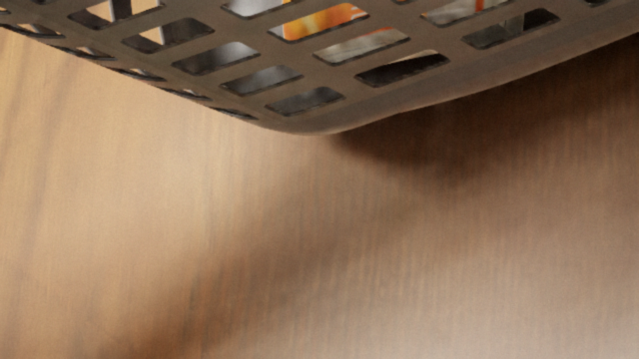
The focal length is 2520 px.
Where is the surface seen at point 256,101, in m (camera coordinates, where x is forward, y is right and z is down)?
(0.737, -0.019, -0.023)

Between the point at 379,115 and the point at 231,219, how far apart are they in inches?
3.12

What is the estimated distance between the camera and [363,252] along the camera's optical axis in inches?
30.71

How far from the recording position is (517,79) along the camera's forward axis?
0.770 m

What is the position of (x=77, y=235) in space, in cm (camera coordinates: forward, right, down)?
(84.8, -8.2, 1.9)

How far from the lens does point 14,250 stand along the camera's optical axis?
0.862 meters

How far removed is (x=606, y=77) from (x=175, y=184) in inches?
6.24

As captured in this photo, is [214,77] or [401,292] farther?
[401,292]

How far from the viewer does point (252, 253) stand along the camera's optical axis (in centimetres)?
80.4

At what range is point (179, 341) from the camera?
80.8cm

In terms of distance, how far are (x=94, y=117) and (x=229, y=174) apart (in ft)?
0.217

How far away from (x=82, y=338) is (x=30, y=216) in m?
0.055

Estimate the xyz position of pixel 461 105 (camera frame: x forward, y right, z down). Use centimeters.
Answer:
(77.9, 4.4, -2.3)

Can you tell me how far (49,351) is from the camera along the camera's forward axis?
83.7 centimetres

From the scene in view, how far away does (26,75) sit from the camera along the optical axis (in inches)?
34.93

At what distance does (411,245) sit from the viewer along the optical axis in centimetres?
77.1

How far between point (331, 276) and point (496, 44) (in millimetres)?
106

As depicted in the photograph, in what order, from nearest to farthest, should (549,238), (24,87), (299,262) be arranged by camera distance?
(549,238) < (299,262) < (24,87)

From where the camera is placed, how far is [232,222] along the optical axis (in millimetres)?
813

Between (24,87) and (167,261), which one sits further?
(24,87)

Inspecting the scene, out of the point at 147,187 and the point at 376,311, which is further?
the point at 147,187

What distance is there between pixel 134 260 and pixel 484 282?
13.6 centimetres

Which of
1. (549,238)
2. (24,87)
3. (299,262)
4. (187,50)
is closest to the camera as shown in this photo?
(187,50)
